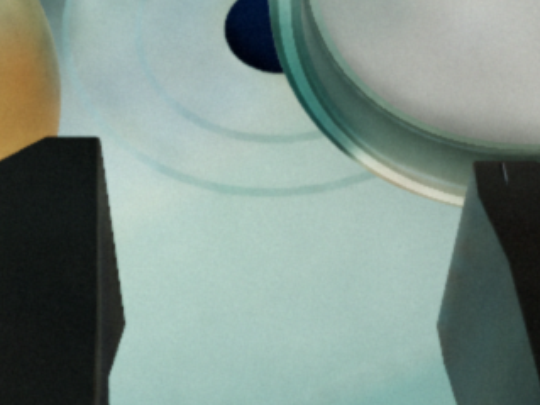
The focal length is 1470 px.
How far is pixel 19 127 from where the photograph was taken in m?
0.188

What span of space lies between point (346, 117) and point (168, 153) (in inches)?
3.16

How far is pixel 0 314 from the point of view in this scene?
0.344 feet

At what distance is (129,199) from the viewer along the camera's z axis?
0.786ft

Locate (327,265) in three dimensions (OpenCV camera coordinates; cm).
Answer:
(1.0, 1.1, 25.3)

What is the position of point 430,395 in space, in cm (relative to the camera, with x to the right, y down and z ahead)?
(2.9, 3.4, 26.6)

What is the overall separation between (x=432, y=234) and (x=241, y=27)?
4.7 cm

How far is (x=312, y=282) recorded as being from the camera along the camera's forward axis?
0.839 ft

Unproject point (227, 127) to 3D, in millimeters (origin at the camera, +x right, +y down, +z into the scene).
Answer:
(-7, -12, 233)

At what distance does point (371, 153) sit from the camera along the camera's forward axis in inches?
6.33

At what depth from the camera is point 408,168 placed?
163 mm

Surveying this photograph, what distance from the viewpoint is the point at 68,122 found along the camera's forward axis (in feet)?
0.745

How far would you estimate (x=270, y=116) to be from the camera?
232 mm

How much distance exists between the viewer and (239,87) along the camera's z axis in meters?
0.228
